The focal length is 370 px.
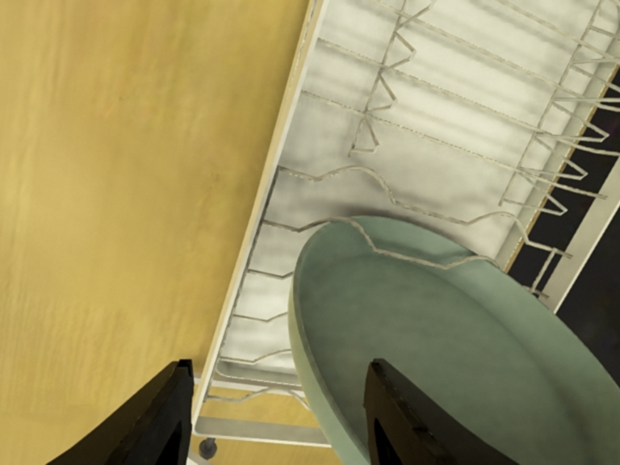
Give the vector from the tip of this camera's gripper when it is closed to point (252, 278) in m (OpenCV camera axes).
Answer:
(-0.037, -0.002, 0.186)

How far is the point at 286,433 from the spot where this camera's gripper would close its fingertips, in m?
0.21

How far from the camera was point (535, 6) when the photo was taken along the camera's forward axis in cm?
27.2

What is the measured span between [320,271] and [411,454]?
0.561 feet

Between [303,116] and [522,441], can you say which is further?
[303,116]

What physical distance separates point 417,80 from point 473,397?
19.0 centimetres

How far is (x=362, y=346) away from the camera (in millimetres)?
202

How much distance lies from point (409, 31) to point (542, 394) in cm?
24.4

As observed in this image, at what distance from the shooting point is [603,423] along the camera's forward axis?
0.737ft

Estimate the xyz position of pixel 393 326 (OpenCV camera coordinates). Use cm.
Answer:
(4.9, 5.6, 22.5)

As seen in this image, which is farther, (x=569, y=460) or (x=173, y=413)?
(x=569, y=460)

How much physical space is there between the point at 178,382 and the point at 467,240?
295mm

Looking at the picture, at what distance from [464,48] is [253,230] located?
0.20 metres

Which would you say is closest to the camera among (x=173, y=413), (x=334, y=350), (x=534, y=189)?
(x=173, y=413)

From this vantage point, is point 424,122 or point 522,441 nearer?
point 522,441

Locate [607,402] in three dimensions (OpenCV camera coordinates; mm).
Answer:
(170, 98, 229)

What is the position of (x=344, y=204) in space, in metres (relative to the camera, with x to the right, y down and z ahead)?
(0.025, -0.021, 0.282)

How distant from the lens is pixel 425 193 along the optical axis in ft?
0.98

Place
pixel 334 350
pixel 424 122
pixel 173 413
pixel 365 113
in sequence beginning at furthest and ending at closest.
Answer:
1. pixel 424 122
2. pixel 365 113
3. pixel 334 350
4. pixel 173 413

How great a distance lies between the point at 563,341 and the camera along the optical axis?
258 mm

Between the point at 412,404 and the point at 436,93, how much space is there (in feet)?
0.82

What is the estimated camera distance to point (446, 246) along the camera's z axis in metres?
0.29

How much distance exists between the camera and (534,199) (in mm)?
321

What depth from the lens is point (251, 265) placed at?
27.7 centimetres

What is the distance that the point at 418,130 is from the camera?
0.28 meters

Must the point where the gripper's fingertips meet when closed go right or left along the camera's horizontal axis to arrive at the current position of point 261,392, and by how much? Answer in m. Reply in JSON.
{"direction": "left", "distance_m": 0.028}

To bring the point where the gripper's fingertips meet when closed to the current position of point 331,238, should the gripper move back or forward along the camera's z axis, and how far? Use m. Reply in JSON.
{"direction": "forward", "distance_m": 0.148}
